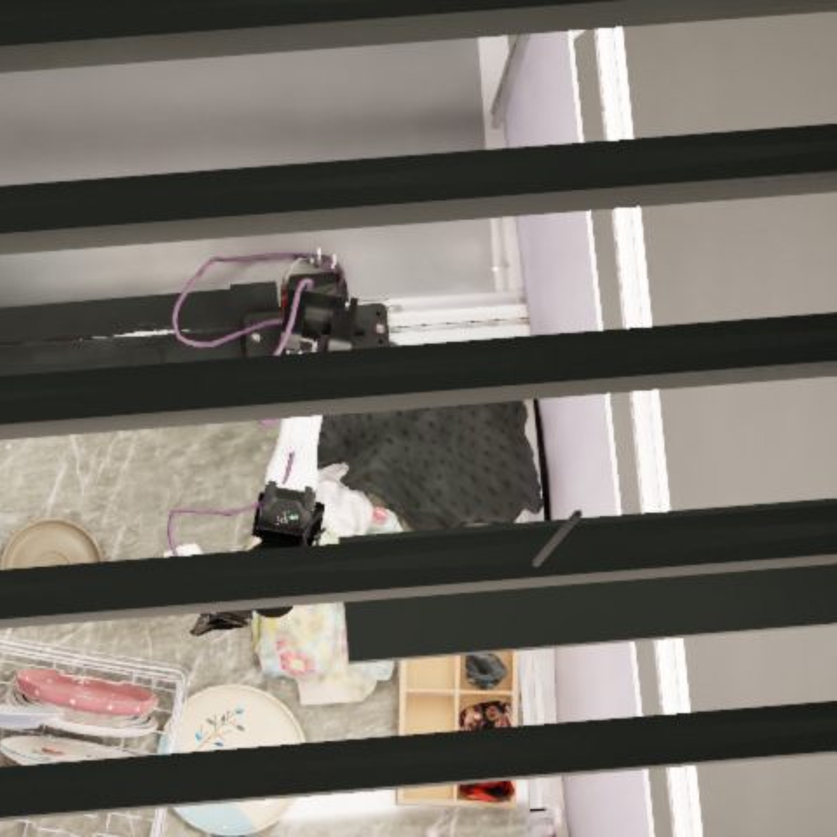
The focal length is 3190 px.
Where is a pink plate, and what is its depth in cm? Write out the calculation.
Location: (121, 701)
Edge pixels: (15, 682), (156, 704)
Size in pixels = sqrt((156 - 15)^2 + (704 - 682)^2) = 143 px
Actual size ≈ 19.0 cm
Distance = focal length * actual size / size in pixels = 3190 * 19.0 / 143 = 423.8 cm
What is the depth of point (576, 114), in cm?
364.6
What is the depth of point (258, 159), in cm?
451.7
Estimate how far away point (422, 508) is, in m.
4.413
